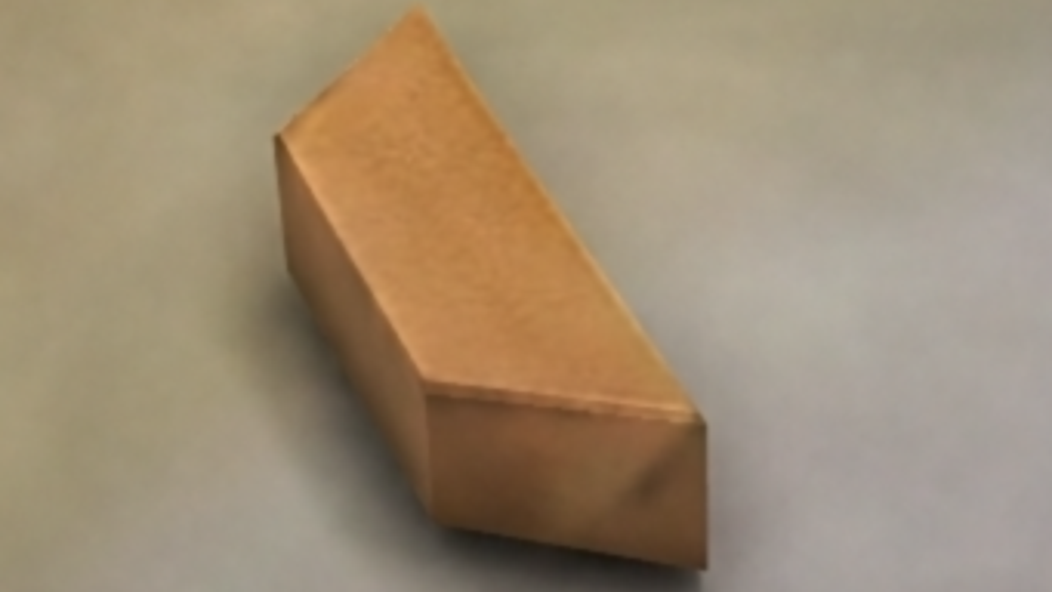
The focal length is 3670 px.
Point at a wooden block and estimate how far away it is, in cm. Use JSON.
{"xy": [464, 319], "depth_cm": 33.8}
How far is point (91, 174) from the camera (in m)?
0.38
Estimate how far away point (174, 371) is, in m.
0.36
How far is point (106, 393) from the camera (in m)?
0.36
